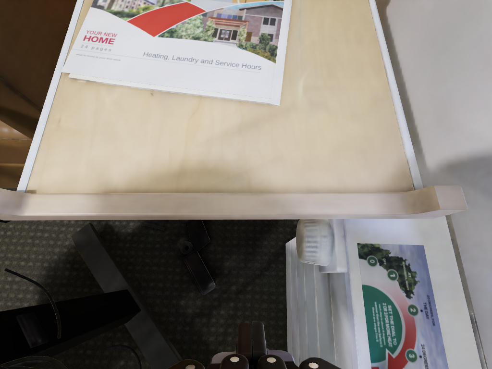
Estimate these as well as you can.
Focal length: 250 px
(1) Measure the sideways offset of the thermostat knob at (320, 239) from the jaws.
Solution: Right 87 millimetres
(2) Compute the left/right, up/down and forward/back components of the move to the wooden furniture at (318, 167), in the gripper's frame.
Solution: Right 62 millimetres, up 117 millimetres, forward 55 millimetres
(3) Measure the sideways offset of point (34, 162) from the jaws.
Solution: Left 193 millimetres
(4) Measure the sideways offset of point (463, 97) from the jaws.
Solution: Right 247 millimetres
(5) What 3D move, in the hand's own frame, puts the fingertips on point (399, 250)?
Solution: Right 172 millimetres, up 35 millimetres, forward 127 millimetres
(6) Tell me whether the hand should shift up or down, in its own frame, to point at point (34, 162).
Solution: Up
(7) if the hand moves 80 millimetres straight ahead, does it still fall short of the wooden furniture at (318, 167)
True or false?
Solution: False
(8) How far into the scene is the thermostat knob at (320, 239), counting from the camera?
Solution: 296 millimetres
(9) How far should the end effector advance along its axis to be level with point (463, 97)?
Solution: 110 millimetres
